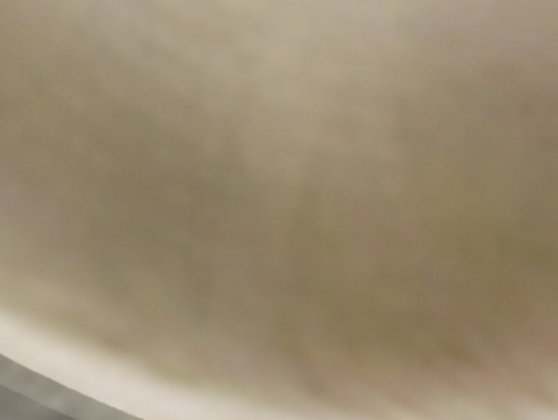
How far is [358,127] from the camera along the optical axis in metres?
0.098

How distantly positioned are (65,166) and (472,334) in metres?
0.029

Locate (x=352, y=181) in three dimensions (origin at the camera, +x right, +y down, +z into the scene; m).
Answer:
(0.005, -0.002, 0.095)

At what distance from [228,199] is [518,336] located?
0.071ft

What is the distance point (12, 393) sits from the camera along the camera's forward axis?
7.1 cm

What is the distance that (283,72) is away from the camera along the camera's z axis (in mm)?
99

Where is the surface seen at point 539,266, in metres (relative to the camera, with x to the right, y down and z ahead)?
(0.018, 0.004, 0.091)

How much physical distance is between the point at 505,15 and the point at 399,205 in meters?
0.022

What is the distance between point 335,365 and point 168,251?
1.3 cm

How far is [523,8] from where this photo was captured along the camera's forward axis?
106 mm

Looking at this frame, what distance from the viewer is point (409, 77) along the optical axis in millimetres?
102

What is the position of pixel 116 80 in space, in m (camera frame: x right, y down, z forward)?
(-0.011, -0.009, 0.091)

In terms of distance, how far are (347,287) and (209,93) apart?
1.8 centimetres

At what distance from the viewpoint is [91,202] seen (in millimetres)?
84

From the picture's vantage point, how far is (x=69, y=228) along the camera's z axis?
0.081m

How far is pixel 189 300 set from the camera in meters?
0.082

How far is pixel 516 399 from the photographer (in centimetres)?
8.3
